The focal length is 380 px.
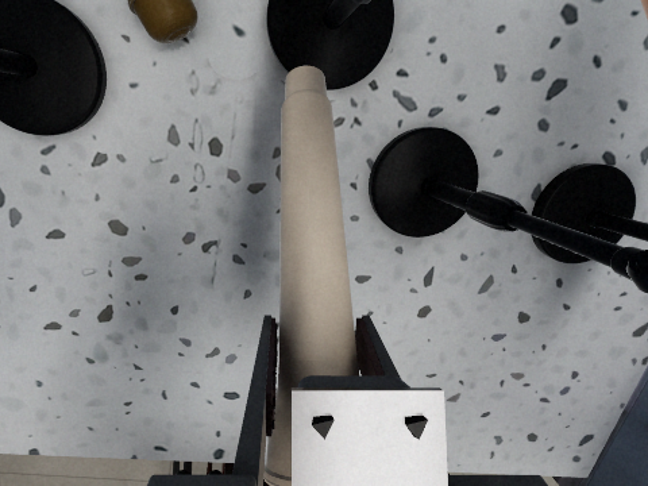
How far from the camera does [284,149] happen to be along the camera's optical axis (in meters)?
0.197

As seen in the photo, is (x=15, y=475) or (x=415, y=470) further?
(x=15, y=475)

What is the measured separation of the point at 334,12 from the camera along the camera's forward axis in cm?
29.2

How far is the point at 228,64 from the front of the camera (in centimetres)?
33.8

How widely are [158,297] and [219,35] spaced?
10.55 inches

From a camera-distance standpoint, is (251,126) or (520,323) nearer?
(251,126)

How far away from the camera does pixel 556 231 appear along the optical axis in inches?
9.07

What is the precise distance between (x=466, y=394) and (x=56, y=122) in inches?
22.06

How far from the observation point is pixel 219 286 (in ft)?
1.329

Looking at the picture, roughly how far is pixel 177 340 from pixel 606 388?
22.68 inches

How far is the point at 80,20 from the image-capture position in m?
0.297

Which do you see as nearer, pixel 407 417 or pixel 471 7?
pixel 407 417

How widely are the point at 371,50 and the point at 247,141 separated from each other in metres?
0.139

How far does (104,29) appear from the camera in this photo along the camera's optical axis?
31.0 cm

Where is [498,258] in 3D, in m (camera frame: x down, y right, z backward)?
(0.018, 0.199, -0.459)

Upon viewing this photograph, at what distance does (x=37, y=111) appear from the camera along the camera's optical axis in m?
0.303

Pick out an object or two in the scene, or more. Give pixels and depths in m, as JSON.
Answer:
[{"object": "black stand", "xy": [62, 74], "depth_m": 0.298}]

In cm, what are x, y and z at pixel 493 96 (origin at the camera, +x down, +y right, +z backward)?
(-14.6, 16.7, -39.6)
